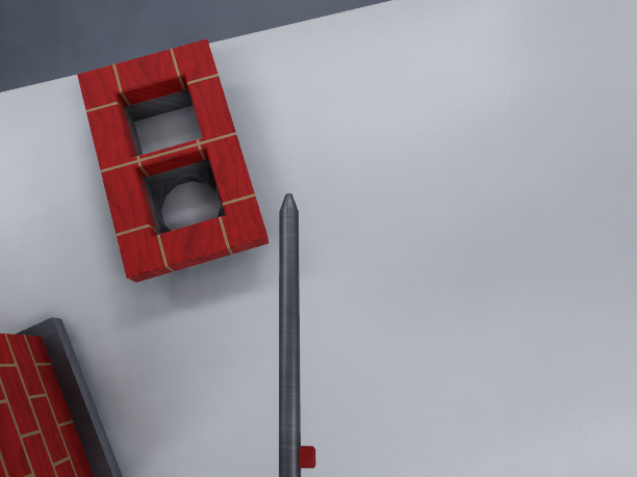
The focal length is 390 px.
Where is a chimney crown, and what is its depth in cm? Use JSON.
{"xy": [149, 82], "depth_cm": 23.8}
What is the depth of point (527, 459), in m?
0.231
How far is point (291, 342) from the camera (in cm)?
11.0
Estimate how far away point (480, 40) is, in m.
0.274
